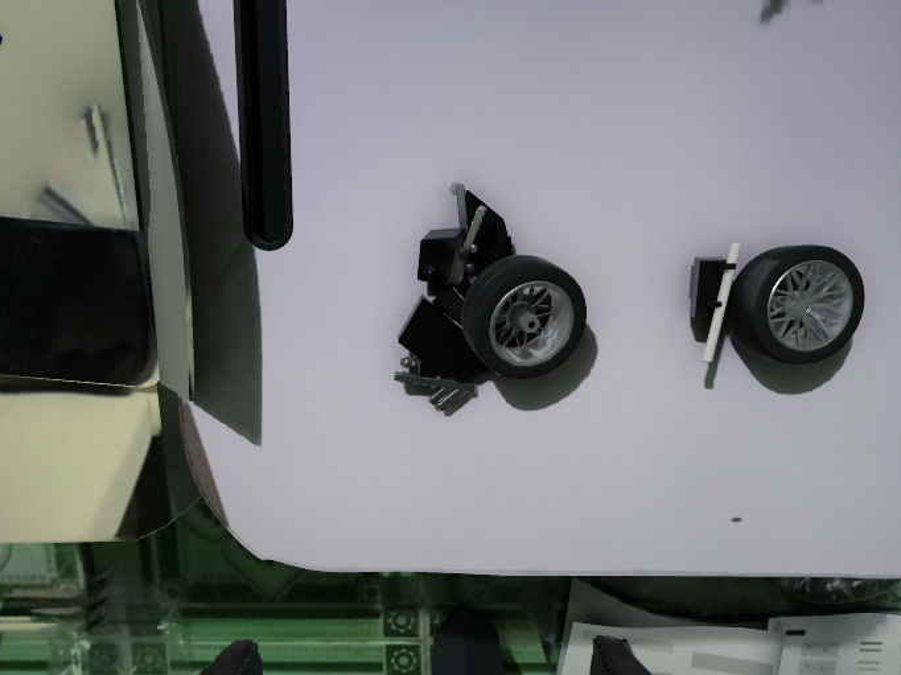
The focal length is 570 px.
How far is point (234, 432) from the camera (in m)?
0.268
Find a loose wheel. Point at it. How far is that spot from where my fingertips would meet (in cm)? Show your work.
Where the fingertips would meet: pixel (426, 665), depth: about 9.5 cm
Loose wheel: pixel (564, 322), depth: about 23.4 cm
Forward = object depth - fingertip depth = 23.4 - 9.5 = 13.9 cm
Right of the fingertips: about 5.6 cm
Down from the fingertips: about -7.1 cm
Total distance = sqrt(forward^2 + right^2 + down^2) = sqrt(13.9^2 + 5.6^2 + (-7.1)^2) = 16.6 cm
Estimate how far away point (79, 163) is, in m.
0.275
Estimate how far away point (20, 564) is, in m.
0.564
